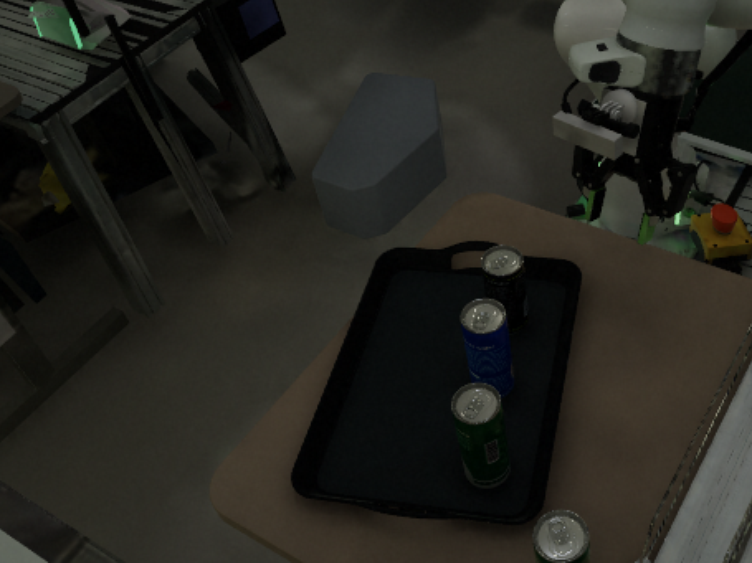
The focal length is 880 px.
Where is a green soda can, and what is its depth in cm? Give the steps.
Pixel: (490, 466)
Opposite edges: (458, 439), (505, 431)
Apparent span = √((505 − 458)² + (439 − 431)²) = 48 px
True span ≈ 5.1 cm
Distance = focal length × true span ÷ apparent span = 880 × 5.1 ÷ 48 = 93.5 cm
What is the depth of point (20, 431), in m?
2.248
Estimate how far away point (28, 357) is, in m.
2.218
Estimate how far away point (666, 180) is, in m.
1.386
